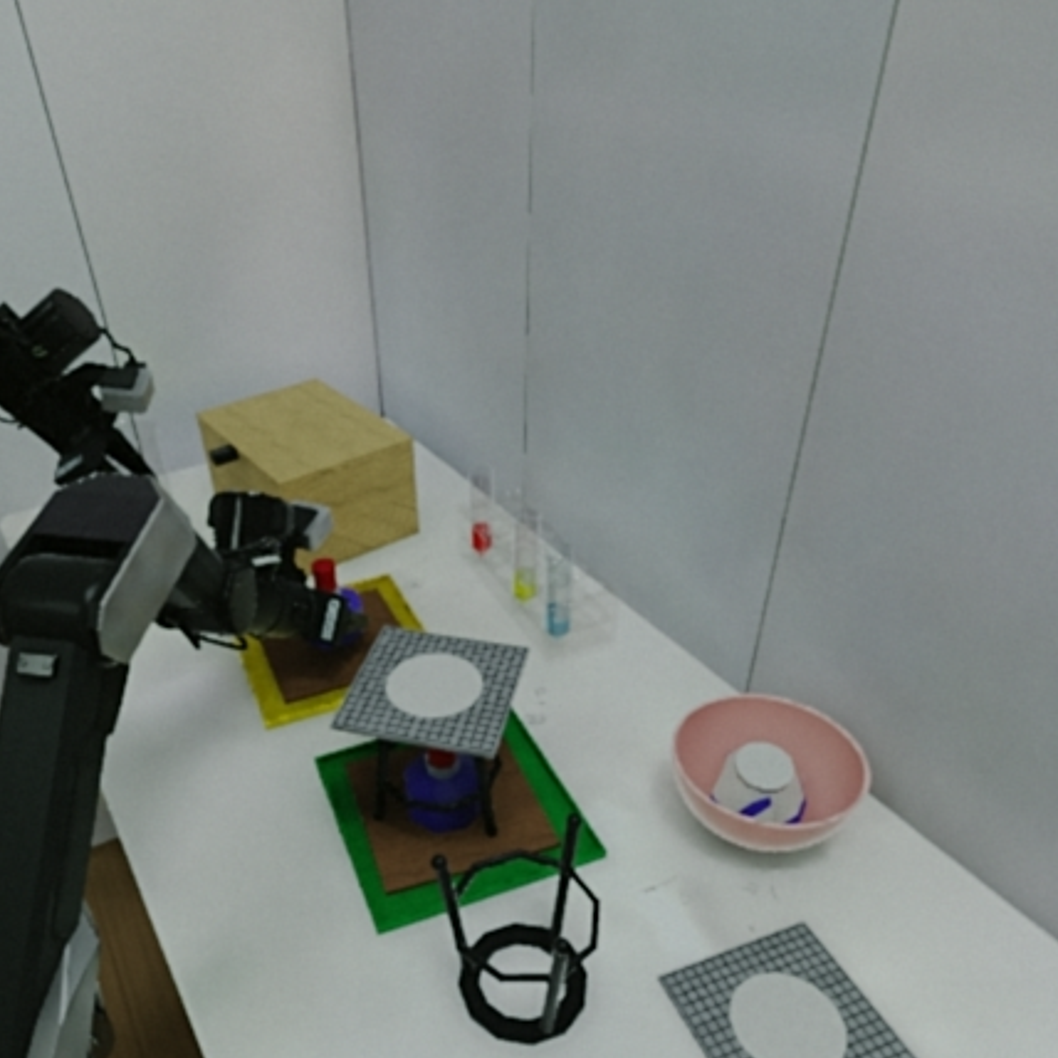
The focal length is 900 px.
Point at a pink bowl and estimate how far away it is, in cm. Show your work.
Location: (821, 747)
Edge pixels: (675, 772), (869, 772)
Size in the image = 869 - 675 = 194 px
Actual size ≈ 15.0 cm
Distance from the camera = focal length × actual size / size in the image = 900 × 15.0 / 194 = 69.6 cm
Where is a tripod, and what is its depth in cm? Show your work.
Location: (552, 1009)
Edge pixels: (509, 852), (549, 1040)
Size in the image = √((549 - 509)² + (1040 - 852)²) = 192 px
Actual size ≈ 12.7 cm
Distance from the camera = focal length × actual size / size in the image = 900 × 12.7 / 192 = 59.5 cm
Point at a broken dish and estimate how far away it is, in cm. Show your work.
Location: (760, 777)
Edge pixels: (722, 771), (803, 791)
Size in the image = √((803 - 722)² + (791 - 771)²) = 83 px
Actual size ≈ 6.6 cm
Distance from the camera = focal length × actual size / size in the image = 900 × 6.6 / 83 = 71.6 cm
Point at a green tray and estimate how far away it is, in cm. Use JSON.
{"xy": [339, 787], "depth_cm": 81.1}
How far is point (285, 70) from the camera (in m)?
1.13
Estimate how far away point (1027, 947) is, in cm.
65.2
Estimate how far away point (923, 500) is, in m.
0.64
